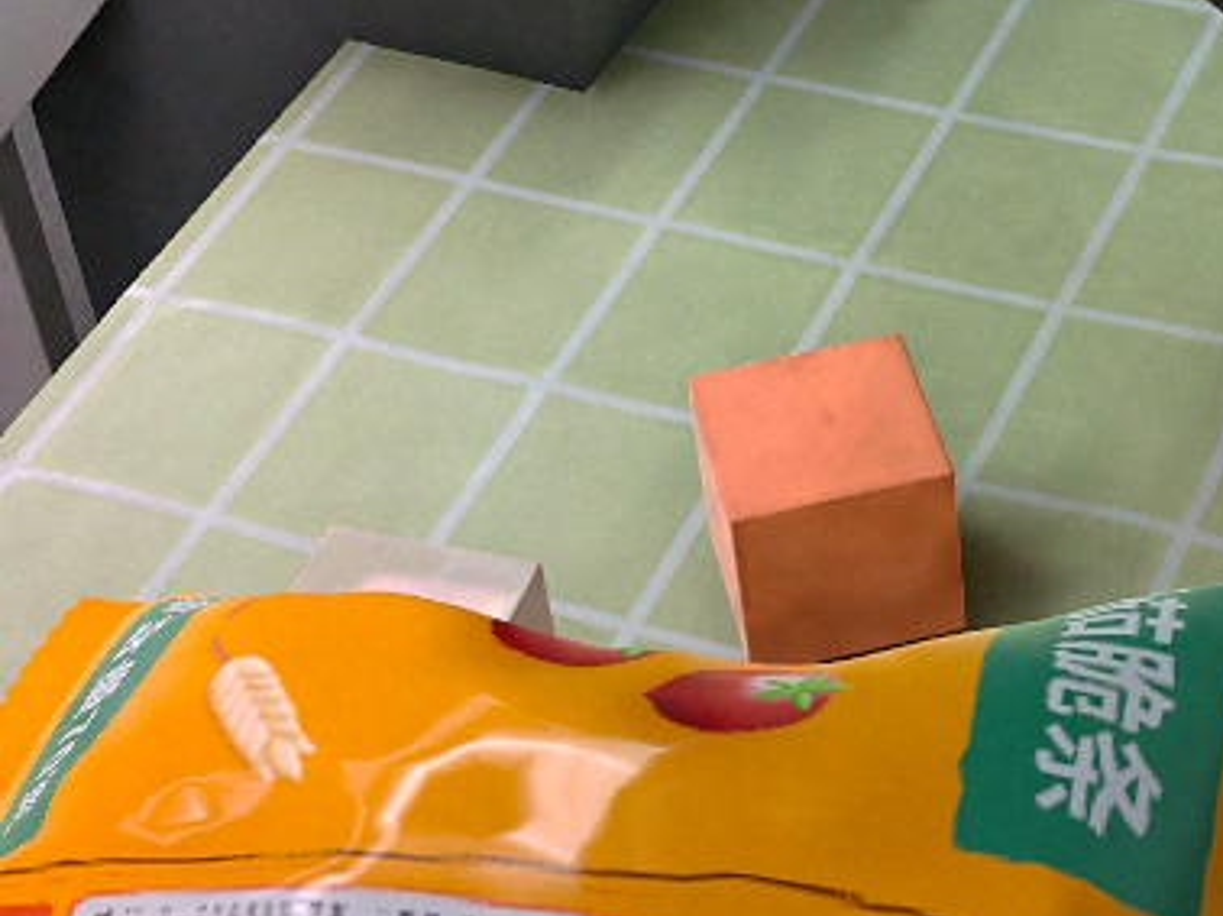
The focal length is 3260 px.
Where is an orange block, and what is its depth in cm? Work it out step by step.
Pixel: (875, 525)
Edge pixels: (799, 353), (863, 649)
Size in the image = sqrt((863 - 799)^2 + (649 - 353)^2) = 303 px
True size ≈ 4.8 cm
Depth = focal length * true size / size in the image = 3260 * 4.8 / 303 = 51.6 cm
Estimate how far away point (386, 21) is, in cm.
64.0
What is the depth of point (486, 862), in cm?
36.1
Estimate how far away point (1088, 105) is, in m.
0.62
